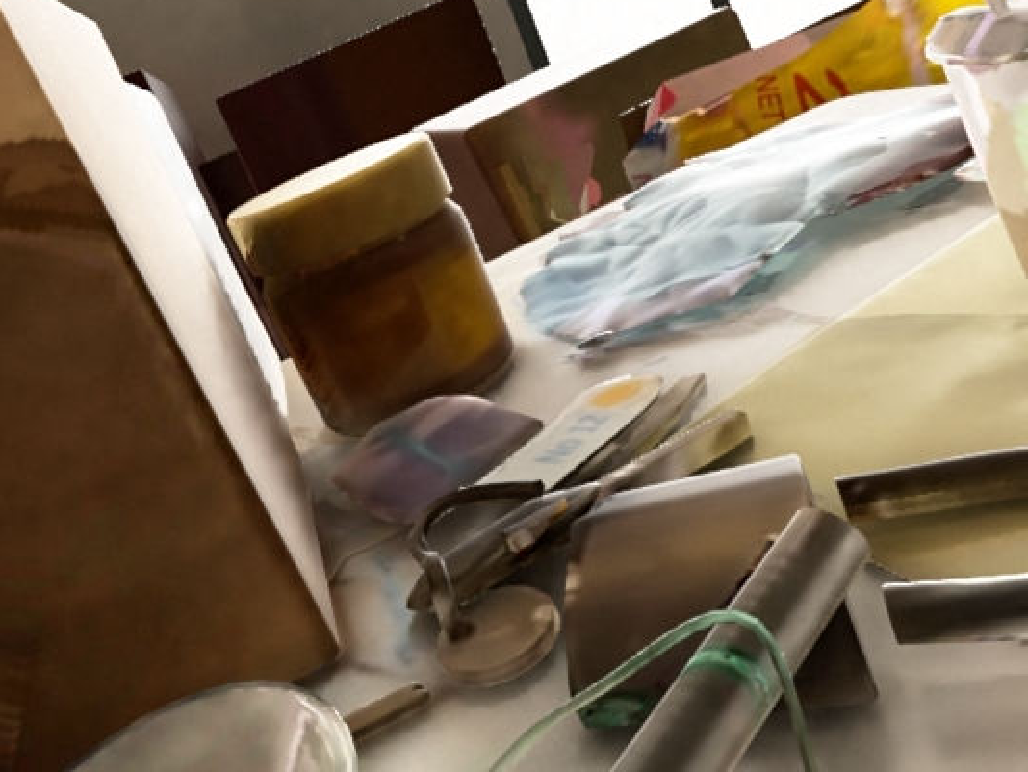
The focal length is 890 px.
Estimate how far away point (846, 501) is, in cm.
14.9
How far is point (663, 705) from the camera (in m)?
0.115
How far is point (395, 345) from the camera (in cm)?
27.4
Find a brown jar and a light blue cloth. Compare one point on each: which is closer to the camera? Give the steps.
Brown jar: pixel (391, 299), depth ≈ 27.1 cm
Light blue cloth: pixel (688, 228), depth ≈ 31.9 cm
Depths: 27.1 < 31.9
Closer to the camera: brown jar
